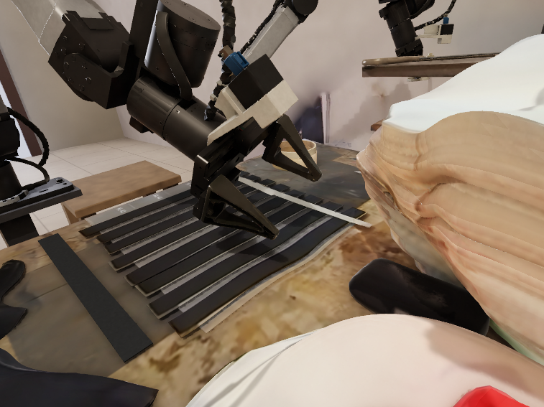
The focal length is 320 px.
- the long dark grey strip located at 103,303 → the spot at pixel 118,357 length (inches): 2.9
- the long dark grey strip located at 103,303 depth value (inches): 12.8
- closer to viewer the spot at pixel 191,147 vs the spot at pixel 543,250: spot at pixel 543,250
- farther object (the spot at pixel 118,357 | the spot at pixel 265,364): spot at pixel 118,357
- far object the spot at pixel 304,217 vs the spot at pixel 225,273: spot at pixel 304,217
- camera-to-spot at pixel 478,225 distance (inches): 6.4
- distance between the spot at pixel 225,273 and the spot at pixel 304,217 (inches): 5.8
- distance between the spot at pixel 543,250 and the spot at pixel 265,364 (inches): 7.1
